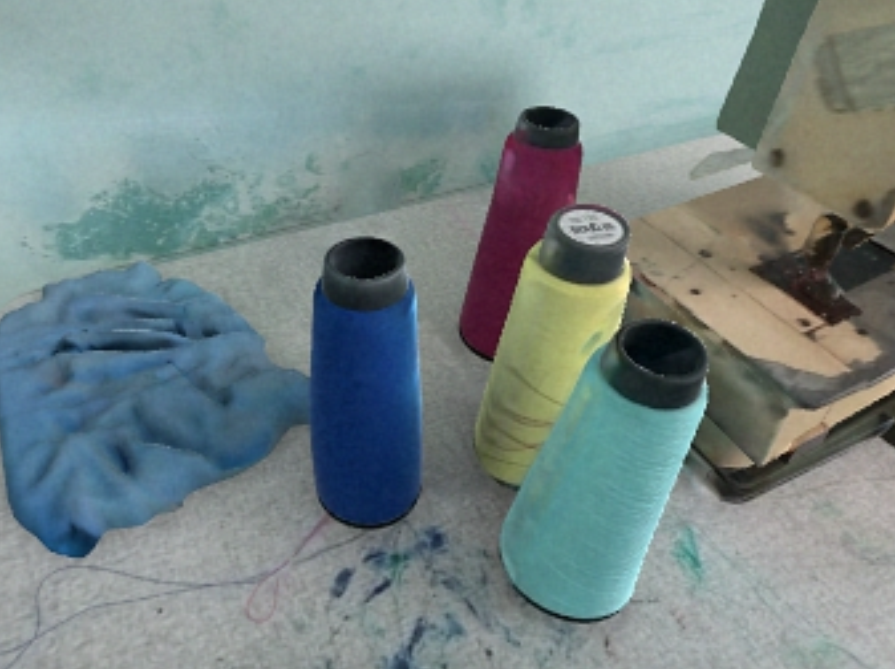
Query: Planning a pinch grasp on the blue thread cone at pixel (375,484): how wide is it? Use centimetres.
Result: About 5.3 cm.
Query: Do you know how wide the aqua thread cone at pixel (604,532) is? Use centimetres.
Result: About 5.3 cm.
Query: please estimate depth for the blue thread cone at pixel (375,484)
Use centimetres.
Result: About 31.8 cm.
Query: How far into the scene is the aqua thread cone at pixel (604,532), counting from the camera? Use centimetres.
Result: About 25.8 cm.
